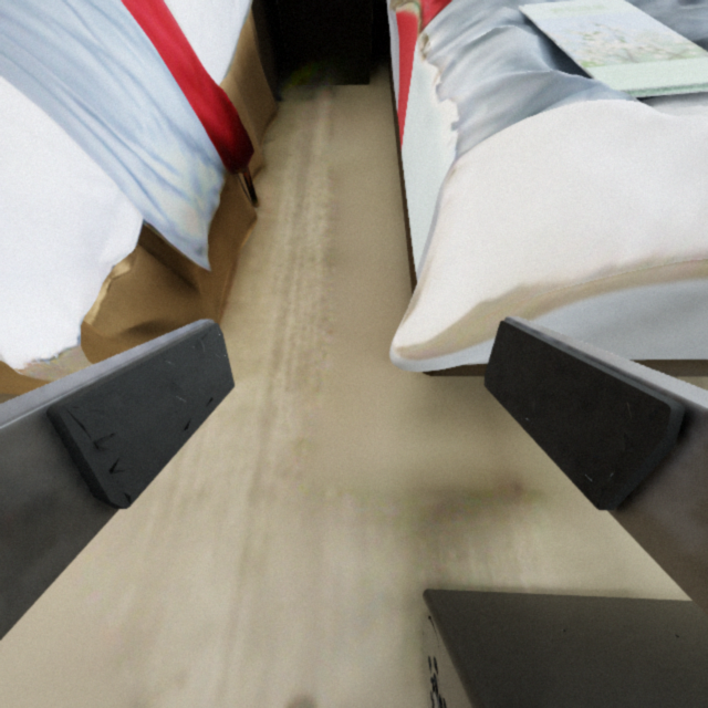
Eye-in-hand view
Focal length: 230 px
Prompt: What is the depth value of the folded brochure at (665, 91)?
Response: About 20.4 cm from the camera.

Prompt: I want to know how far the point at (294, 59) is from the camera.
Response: About 115.8 cm.

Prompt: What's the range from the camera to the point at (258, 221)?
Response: 87.8 cm.

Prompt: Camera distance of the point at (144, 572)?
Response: Approximately 49.8 cm.

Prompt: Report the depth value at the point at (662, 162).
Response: Estimated at 16.2 cm.

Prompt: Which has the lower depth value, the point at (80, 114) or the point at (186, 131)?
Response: The point at (80, 114) is nearer the lens.

